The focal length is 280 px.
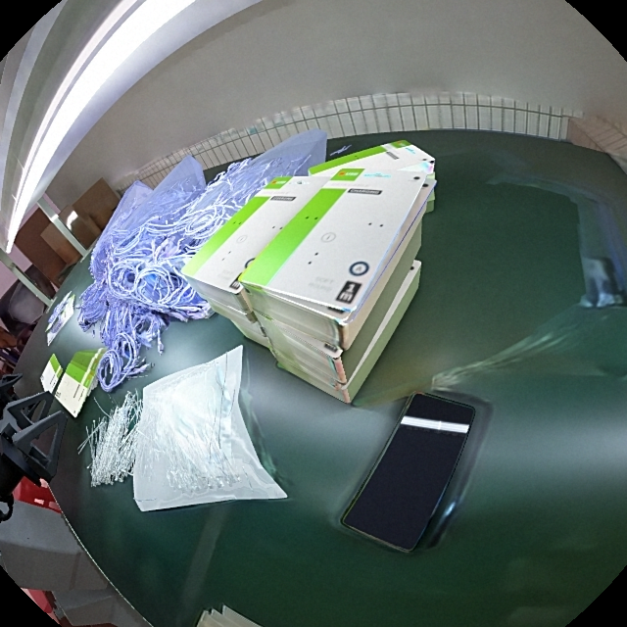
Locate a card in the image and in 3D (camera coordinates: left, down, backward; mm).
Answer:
[77, 385], at (530, 162, -449)

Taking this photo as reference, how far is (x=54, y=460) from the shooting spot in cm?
18.6

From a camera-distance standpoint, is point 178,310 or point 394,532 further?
point 178,310

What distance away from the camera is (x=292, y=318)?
0.681ft

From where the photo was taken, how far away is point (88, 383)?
0.438 m

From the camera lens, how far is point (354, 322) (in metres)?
0.184

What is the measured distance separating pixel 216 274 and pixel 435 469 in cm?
28.1

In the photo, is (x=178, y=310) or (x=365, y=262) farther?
(x=178, y=310)

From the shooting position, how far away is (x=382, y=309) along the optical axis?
240 mm

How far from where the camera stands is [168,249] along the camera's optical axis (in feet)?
1.505

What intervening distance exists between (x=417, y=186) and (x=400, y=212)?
46mm

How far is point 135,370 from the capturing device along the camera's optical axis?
42.7 centimetres

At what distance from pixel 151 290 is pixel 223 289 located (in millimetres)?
334

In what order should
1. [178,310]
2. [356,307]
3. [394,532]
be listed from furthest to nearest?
[178,310]
[394,532]
[356,307]

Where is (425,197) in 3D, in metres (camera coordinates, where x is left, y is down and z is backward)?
(-0.100, -0.103, -0.217)

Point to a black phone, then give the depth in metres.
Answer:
(407, 461), 0.233 metres

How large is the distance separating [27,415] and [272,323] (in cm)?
81.7

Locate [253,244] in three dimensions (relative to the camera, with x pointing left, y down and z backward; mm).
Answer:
(58, -66, -256)

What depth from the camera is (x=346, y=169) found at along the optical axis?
0.283m
